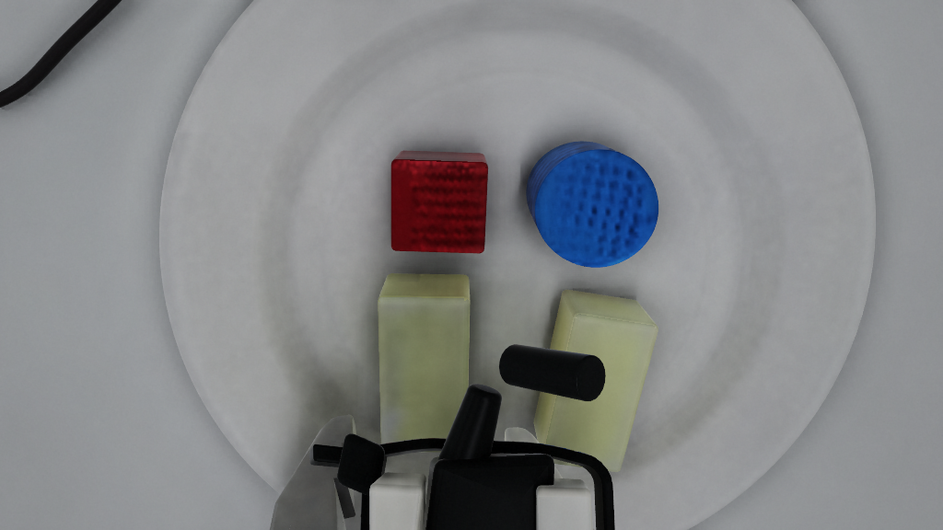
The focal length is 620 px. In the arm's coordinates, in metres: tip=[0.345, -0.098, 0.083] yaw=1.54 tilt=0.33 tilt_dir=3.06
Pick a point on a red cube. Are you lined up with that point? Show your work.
Red cube: at (439, 209)
Where the gripper would land: (442, 400)
Error right in the image ≈ 0.001 m
Error up in the image ≈ 0.046 m
Image right, in the arm's axes = (cos(yaw), sin(yaw)) = (cos(1.54), sin(1.54)) = (0.031, 1.000)
Image up, in the arm's axes = (-sin(yaw), cos(yaw)) = (-1.000, 0.031)
Move = error right · image right + error up · image up = 0.001 · (0.031, 1.000) + 0.046 · (-1.000, 0.031) = (-0.046, 0.002) m
Target = tip + move = (0.345, -0.098) + (-0.046, 0.002) = (0.299, -0.096) m
Distance to move = √((-0.046)² + 0.002²) = 0.046 m
Lined up (within 0.02 m)? 0.046 ≥ 0.02, so no
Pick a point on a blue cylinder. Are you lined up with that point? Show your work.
Blue cylinder: at (600, 189)
Where the gripper would land: (442, 400)
Error right in the image ≈ 0.034 m
Error up in the image ≈ 0.051 m
Image right, in the arm's axes = (cos(yaw), sin(yaw)) = (cos(1.54), sin(1.54)) = (0.031, 1.000)
Image up, in the arm's axes = (-sin(yaw), cos(yaw)) = (-1.000, 0.031)
Move = error right · image right + error up · image up = 0.034 · (0.031, 1.000) + 0.051 · (-1.000, 0.031) = (-0.050, 0.036) m
Target = tip + move = (0.345, -0.098) + (-0.050, 0.036) = (0.295, -0.062) m
Distance to move = √((-0.050)² + 0.036²) = 0.062 m
Lined up (within 0.02 m)? 0.062 ≥ 0.02, so no
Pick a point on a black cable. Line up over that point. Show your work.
Black cable: at (21, 88)
Where the gripper would land: (442, 400)
Error right in the image ≈ -0.095 m
Error up in the image ≈ 0.071 m
Image right, in the arm's axes = (cos(yaw), sin(yaw)) = (cos(1.54), sin(1.54)) = (0.031, 1.000)
Image up, in the arm's axes = (-sin(yaw), cos(yaw)) = (-1.000, 0.031)
Move = error right · image right + error up · image up = -0.095 · (0.031, 1.000) + 0.071 · (-1.000, 0.031) = (-0.074, -0.093) m
Target = tip + move = (0.345, -0.098) + (-0.074, -0.093) = (0.271, -0.191) m
Distance to move = √((-0.074)² + (-0.093)²) = 0.119 m
Lined up before the move (within 0.02 m)? 0.119 ≥ 0.02, so no
